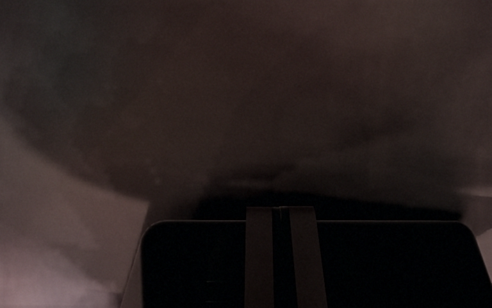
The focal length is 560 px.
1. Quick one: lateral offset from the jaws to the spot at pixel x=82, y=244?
left: 2.2 inches
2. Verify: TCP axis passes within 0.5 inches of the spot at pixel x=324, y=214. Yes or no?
no
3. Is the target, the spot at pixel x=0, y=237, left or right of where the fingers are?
left
